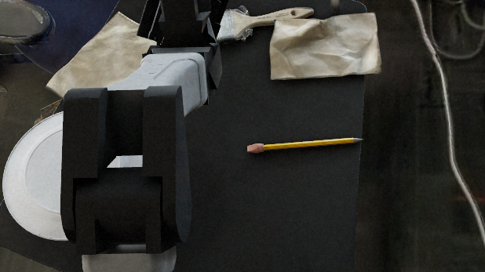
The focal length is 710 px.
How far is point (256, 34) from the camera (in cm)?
109.4
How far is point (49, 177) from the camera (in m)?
0.92
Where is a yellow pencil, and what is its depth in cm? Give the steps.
Pixel: (268, 147)
Edges: (247, 148), (356, 142)
Apparent size = sqrt((356 - 247)^2 + (148 - 142)^2) = 109 px
Physical size: about 15.5 cm
Depth = focal length * physical size / apparent size = 710 * 15.5 / 109 = 101.0 cm
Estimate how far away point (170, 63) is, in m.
0.69
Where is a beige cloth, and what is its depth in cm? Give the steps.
Pixel: (289, 48)
Edges: (269, 51), (379, 42)
Apparent size = sqrt((379 - 269)^2 + (51 - 42)^2) = 110 px
Physical size: about 16.5 cm
Depth = focal length * physical size / apparent size = 710 * 16.5 / 110 = 106.5 cm
